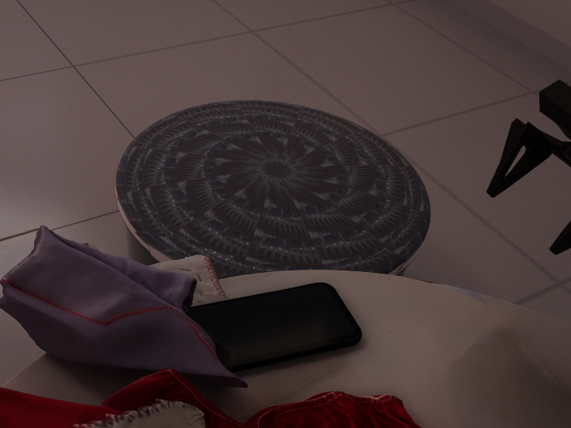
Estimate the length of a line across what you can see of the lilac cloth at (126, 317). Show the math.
Actual size ≈ 18.9 cm
Edges: (4, 275), (215, 348)
Apparent size = √((215 - 4)² + (348 - 275)²) = 223 px
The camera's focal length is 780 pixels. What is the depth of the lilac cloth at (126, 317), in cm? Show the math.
Distance = focal length · actual size / apparent size = 780 · 18.9 / 223 = 66.1 cm
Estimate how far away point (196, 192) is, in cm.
135.1
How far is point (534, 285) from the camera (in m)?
1.809
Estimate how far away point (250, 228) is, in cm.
129.1
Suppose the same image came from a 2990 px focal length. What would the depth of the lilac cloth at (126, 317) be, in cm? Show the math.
Distance = focal length · actual size / apparent size = 2990 · 18.9 / 223 = 253.4 cm
